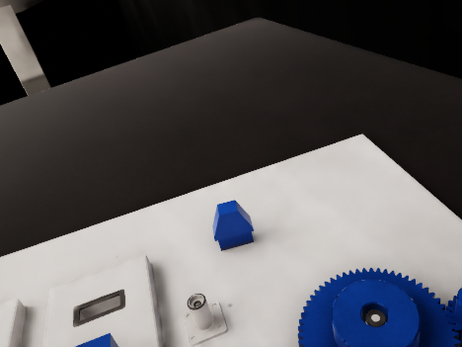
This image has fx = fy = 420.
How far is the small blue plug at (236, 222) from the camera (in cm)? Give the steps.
Physical size ≈ 2.0 cm
Opposite edges: (213, 229), (250, 219)
Size in the image = sqrt((250 - 213)^2 + (229 - 219)^2) = 38 px
Depth = focal length * physical size / size in the image = 420 * 2.0 / 38 = 22.1 cm
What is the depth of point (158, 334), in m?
0.184
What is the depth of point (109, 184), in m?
0.312
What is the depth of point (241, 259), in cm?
22.2
